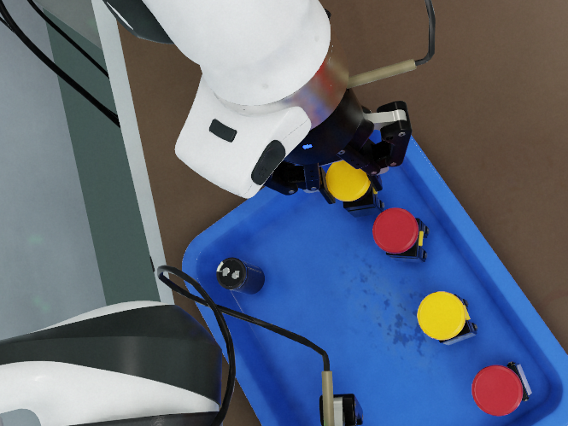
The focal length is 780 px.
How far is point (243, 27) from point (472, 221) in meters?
0.350

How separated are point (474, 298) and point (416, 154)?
0.469 ft

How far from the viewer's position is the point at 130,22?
18.56 inches

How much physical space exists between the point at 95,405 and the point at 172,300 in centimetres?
42.3

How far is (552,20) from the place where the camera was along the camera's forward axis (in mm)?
738

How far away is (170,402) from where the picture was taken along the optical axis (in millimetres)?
406

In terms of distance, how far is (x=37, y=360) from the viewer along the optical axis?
1.312ft

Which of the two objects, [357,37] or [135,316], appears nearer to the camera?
[135,316]

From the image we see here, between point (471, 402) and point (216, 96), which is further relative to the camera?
point (471, 402)

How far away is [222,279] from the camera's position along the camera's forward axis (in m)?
0.741

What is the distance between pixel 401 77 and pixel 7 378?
1.677ft

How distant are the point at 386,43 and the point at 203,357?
1.536ft

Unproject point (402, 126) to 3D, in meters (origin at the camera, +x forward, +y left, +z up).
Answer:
(0.592, -0.090, 0.065)

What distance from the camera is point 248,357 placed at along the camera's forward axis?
749mm

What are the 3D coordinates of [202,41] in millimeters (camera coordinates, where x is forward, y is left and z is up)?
(426, 44, 93)

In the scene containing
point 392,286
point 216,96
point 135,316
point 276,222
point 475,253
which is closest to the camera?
point 135,316

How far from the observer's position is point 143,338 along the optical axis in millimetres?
406

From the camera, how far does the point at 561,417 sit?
0.634 meters

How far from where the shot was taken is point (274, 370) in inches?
29.89

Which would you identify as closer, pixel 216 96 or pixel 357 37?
pixel 216 96

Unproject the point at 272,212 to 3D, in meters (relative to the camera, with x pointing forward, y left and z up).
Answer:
(0.777, 0.012, 0.001)

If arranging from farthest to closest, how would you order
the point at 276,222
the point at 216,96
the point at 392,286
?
the point at 276,222
the point at 392,286
the point at 216,96

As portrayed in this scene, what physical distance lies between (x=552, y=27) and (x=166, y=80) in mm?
409
